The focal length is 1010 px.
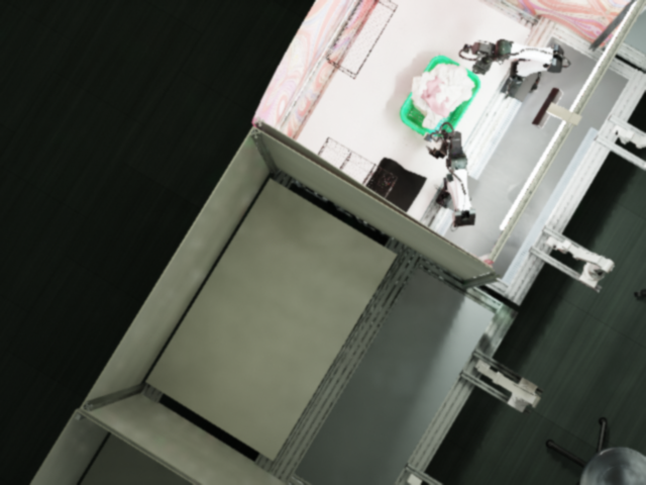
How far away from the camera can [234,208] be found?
4.462m

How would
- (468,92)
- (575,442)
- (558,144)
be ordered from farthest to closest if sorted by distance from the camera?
(575,442), (468,92), (558,144)

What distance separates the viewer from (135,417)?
4.143 metres

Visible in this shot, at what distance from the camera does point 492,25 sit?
4.777 meters

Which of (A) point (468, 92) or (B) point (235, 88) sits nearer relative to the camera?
(A) point (468, 92)

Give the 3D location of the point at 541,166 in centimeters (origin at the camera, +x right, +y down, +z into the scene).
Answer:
(81.7, -28.5, 375.9)

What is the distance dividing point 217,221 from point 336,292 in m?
0.757

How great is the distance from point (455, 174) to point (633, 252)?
1.600m

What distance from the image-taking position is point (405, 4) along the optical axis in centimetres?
479.5

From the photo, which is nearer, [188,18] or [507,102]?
[507,102]

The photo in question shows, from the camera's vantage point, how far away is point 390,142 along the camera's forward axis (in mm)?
4748

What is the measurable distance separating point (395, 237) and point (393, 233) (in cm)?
12.1

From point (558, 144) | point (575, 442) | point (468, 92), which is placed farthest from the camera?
point (575, 442)

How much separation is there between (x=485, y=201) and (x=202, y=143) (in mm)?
1679

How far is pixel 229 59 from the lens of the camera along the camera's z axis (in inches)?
219.29

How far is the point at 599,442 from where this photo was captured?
17.345 ft

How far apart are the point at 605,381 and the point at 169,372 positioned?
2341 millimetres

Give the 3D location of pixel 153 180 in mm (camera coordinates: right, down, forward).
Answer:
(-929, -341, 5530)

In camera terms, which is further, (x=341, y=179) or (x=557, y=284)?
(x=557, y=284)

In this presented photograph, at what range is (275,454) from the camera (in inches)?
183.19

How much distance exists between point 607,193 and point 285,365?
206.7 centimetres

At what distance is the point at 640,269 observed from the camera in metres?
5.431

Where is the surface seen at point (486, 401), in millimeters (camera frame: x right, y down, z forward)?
(875, 853, 5398)
